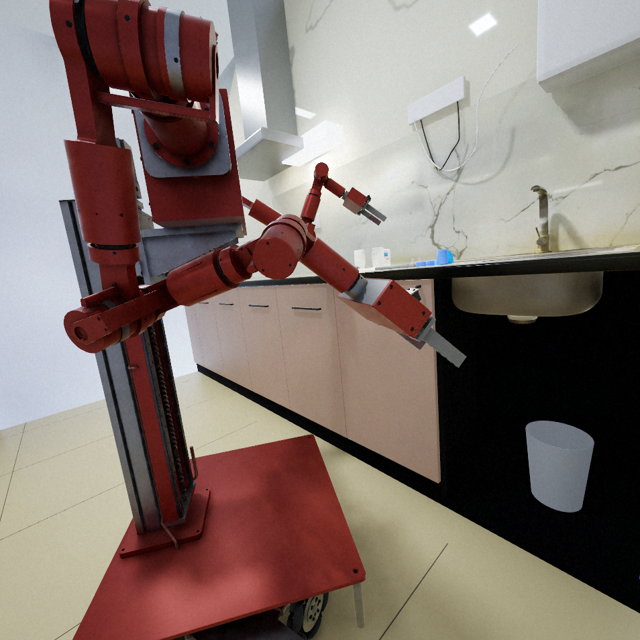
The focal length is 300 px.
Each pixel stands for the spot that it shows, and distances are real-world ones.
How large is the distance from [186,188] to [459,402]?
1314 mm

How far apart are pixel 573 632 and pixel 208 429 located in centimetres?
168.4

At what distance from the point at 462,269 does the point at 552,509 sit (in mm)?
885

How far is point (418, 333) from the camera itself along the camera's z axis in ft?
1.304

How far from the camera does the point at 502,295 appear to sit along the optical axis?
0.917m

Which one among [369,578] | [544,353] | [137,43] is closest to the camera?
[137,43]

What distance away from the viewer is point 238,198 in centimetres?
57.2

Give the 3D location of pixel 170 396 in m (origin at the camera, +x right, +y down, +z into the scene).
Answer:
(-0.407, 0.207, 0.793)

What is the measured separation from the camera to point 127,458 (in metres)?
0.715

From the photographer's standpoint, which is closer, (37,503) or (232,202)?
(232,202)

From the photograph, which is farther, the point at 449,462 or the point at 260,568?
the point at 449,462

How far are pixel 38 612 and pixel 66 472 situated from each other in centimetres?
81.6

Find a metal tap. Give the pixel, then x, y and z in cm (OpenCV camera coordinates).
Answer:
[545,201], at (84.5, -44.7, 114.1)

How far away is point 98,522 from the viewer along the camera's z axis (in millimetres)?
1156

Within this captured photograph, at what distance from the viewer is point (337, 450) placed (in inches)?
58.42

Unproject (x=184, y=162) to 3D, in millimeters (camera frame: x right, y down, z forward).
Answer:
(-233, -269, 499)

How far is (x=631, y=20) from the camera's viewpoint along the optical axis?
33.37 inches

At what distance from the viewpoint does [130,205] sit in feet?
1.207
